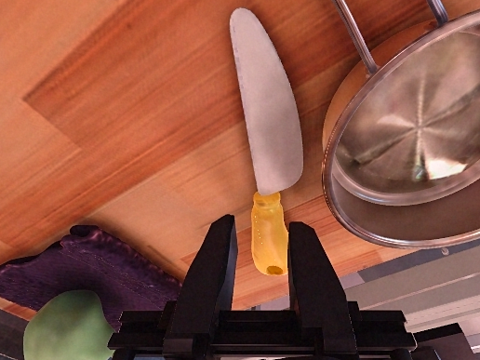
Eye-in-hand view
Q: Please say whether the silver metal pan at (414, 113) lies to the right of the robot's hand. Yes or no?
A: yes
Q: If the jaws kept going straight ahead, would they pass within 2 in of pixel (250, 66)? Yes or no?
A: no
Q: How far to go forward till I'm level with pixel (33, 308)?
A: 0.8 cm
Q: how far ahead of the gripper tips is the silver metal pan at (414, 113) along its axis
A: 1.7 cm
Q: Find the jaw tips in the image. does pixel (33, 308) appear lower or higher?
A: lower
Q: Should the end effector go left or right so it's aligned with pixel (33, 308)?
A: left
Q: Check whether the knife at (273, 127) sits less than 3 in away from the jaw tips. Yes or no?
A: yes
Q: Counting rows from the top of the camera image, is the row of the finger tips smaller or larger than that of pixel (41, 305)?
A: smaller
